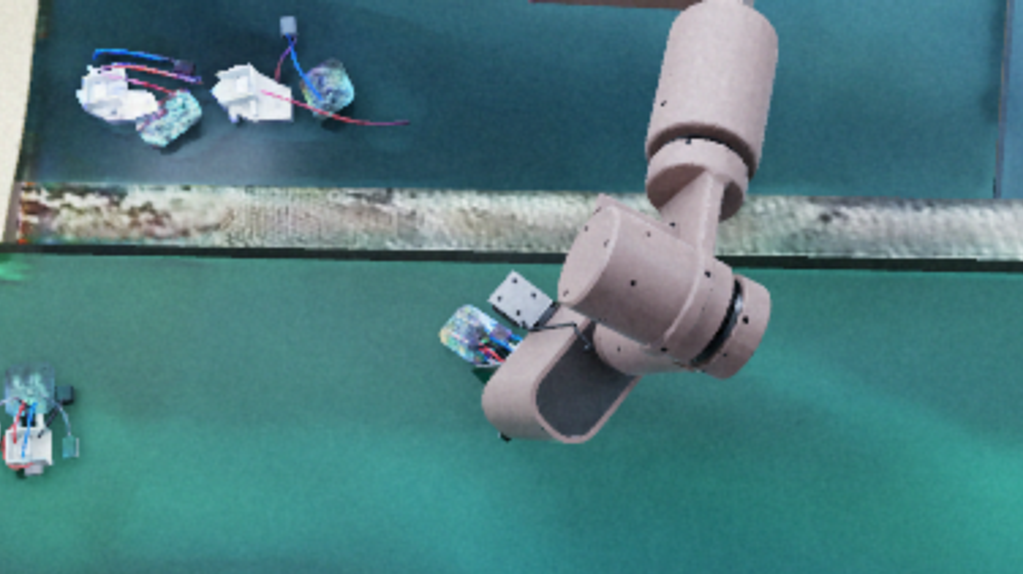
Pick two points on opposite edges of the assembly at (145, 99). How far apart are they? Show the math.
True size ≈ 9.6 cm
Edges: (84, 88), (201, 110)
Apparent size = √((201 - 84)² + (110 - 88)²) = 119 px
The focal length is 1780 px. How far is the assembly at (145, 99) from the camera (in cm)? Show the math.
Distance from the camera = focal length · true size / apparent size = 1780 · 9.6 / 119 = 143.6 cm
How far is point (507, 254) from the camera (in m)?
1.359
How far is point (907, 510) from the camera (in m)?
1.291
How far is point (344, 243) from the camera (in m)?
1.357
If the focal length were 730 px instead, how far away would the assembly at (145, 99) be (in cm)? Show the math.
Distance from the camera = focal length · true size / apparent size = 730 · 9.6 / 119 = 58.9 cm
